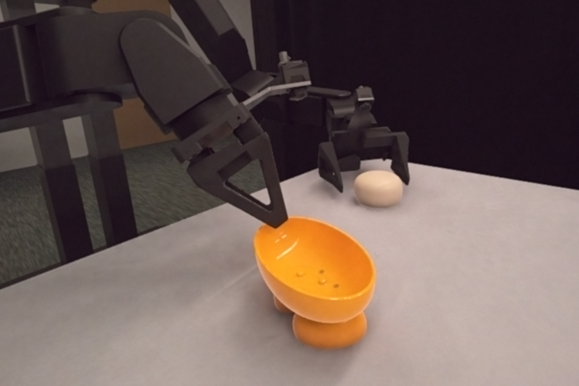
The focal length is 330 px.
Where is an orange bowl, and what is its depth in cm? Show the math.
Pixel: (321, 281)
Edges: (293, 216), (351, 344)
Size in the image = √((351 - 293)² + (344 - 216)²) = 141 px
True size ≈ 11.8 cm
Distance = focal length × true size / size in the image = 330 × 11.8 / 141 = 27.6 cm
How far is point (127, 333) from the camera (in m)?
0.254
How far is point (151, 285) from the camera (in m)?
0.311
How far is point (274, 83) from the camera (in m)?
0.778
